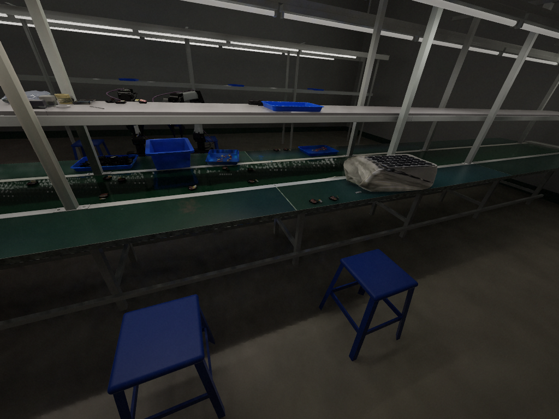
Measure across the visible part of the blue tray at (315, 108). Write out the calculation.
Actual size ≈ 34.8 cm
Opposite edges: (263, 105), (322, 107)
Size in the image = √((322 − 263)² + (107 − 105)²) = 59 px
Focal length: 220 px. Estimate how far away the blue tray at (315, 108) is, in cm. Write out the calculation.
Distance from the camera = focal length × actual size ÷ size in the image = 220 × 34.8 ÷ 59 = 129.8 cm
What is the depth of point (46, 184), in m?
1.22
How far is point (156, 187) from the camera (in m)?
1.27
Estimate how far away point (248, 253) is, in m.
1.91
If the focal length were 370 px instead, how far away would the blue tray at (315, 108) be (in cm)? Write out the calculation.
Distance from the camera = focal length × actual size ÷ size in the image = 370 × 34.8 ÷ 59 = 218.2 cm
